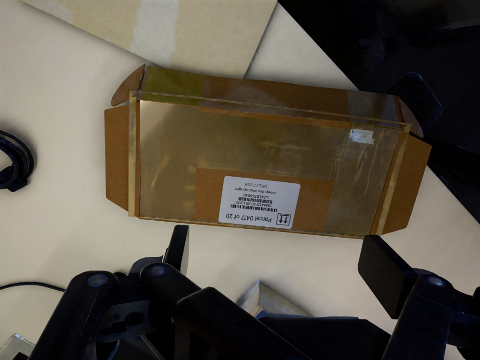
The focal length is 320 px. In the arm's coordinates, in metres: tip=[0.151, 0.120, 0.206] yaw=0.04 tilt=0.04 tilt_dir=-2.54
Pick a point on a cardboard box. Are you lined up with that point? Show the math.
Cardboard box: pixel (253, 180)
Where the gripper would land: (253, 164)
Gap right in the picture ≈ 0.001 m
Gap up in the picture ≈ -0.016 m
Picture right, in the arm's axes = (cos(yaw), sin(yaw)) = (cos(0.04), sin(0.04)) = (0.999, 0.040)
Picture up, in the arm's axes = (-sin(yaw), cos(yaw)) = (-0.040, 0.999)
Move = gap right × picture right + gap up × picture up = 0.001 × (0.999, 0.040) + (-0.016) × (-0.040, 0.999) = (0.002, -0.016) m
Target = tip + move = (0.151, 0.120) + (0.002, -0.016) = (0.153, 0.104) m
Distance to move = √(0.002² + (-0.016)²) = 0.016 m
Lined up (within 0.02 m)? 0.016 < 0.02, so yes
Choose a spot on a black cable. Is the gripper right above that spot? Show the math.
Black cable: pixel (57, 288)
Where the gripper would land: (253, 164)
Gap right in the picture ≈ -0.222 m
Gap up in the picture ≈ -0.189 m
Picture right, in the arm's axes = (cos(yaw), sin(yaw)) = (cos(0.04), sin(0.04)) = (0.999, 0.040)
Picture up, in the arm's axes = (-sin(yaw), cos(yaw)) = (-0.040, 0.999)
Move = gap right × picture right + gap up × picture up = -0.222 × (0.999, 0.040) + (-0.189) × (-0.040, 0.999) = (-0.214, -0.198) m
Target = tip + move = (0.151, 0.120) + (-0.214, -0.198) = (-0.063, -0.078) m
Distance to move = √((-0.214)² + (-0.198)²) = 0.292 m
Lined up (within 0.02 m)? 0.292 ≥ 0.02, so no
